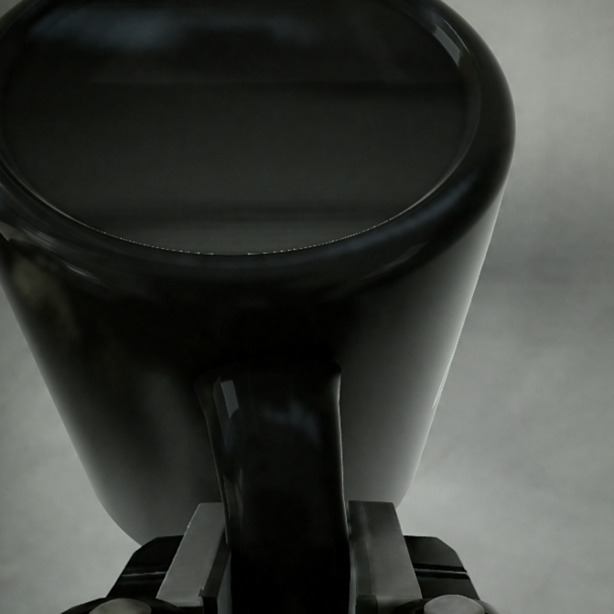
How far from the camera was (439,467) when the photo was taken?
0.24 meters

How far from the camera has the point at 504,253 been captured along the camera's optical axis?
8.64 inches

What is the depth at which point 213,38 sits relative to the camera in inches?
4.94

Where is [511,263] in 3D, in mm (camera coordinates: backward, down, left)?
(-220, -12, -57)

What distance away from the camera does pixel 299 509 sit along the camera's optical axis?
0.09 m

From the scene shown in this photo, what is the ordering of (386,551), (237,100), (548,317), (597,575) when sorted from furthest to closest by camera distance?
(597,575)
(548,317)
(237,100)
(386,551)

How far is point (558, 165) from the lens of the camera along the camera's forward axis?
0.21m

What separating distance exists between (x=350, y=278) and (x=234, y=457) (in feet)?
0.08

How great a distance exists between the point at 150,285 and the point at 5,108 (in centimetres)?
4.2

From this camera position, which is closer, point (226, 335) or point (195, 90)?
point (226, 335)

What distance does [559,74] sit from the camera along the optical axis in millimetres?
207

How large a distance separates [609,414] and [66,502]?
0.17 metres

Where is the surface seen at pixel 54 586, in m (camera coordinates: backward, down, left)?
(-0.251, 0.089, 0.080)

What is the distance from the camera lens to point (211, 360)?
0.332ft

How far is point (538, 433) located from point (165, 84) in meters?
0.16

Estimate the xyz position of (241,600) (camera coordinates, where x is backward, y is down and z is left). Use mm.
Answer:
(-88, 33, 7)

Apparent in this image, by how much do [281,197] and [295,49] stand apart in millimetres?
33

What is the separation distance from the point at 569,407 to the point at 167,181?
16.4 cm

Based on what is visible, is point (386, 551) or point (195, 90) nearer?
point (386, 551)

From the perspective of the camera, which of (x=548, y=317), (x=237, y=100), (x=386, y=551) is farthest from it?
(x=548, y=317)

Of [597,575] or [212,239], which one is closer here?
[212,239]

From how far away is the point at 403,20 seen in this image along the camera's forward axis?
0.427 feet

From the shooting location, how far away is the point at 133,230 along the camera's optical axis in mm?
100
